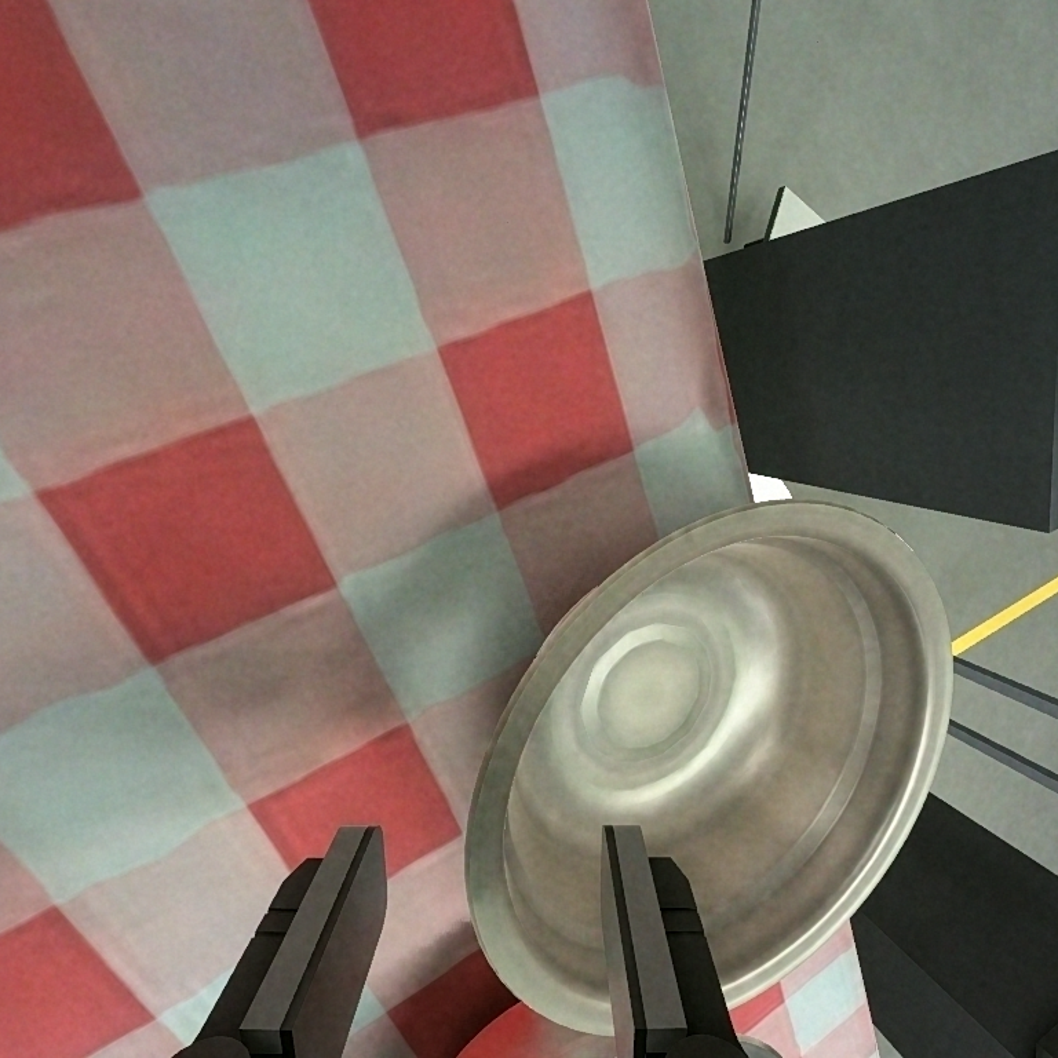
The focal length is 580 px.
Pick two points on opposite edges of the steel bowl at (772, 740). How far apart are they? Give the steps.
Physical size ≈ 13.0 cm
Edges: (553, 1021), (863, 513)
Apparent size = √((863 - 553)² + (1021 - 513)²) = 595 px
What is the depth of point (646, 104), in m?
0.134
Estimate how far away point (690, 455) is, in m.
0.160
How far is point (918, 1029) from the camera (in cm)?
44.5
